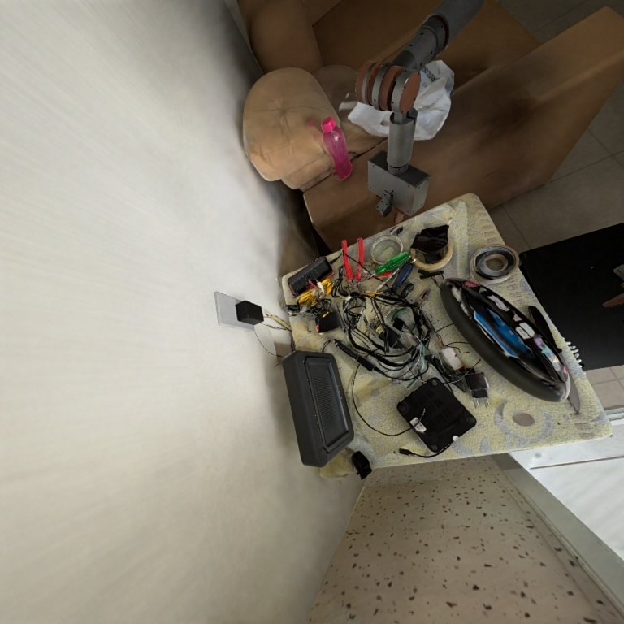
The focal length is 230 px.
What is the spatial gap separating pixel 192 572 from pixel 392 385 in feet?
1.678

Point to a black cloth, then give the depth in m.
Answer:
(430,244), 0.634 m

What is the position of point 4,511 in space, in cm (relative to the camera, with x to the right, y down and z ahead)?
(-25.0, 16.2, 19.0)

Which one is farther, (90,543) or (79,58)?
(79,58)

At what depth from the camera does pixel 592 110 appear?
2.860ft

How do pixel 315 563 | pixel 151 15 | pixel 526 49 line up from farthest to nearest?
pixel 526 49, pixel 151 15, pixel 315 563

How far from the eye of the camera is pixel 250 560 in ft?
1.216

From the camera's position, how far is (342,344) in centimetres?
66.9

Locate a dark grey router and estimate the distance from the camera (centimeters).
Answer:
(326, 406), 55.5 centimeters

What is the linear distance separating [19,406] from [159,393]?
0.133m

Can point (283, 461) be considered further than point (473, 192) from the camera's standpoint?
No

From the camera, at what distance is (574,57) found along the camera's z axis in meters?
0.762

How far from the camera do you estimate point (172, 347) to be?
1.244ft

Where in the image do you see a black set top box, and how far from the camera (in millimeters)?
(457, 419), 532 millimeters

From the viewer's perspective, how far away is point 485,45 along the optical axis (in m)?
1.108

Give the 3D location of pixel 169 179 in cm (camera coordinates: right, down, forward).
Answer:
(-31.6, -29.4, 51.8)

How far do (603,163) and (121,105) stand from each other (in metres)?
2.040

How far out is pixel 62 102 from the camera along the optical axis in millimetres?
357

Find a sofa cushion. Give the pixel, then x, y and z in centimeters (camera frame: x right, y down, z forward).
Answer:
[293, 121], at (-7.6, -78.9, 96.8)

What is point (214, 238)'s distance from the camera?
0.592 metres

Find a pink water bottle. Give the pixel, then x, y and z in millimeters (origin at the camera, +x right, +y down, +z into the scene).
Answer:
(339, 153), at (104, -604, 893)

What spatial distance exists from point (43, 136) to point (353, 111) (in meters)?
0.979
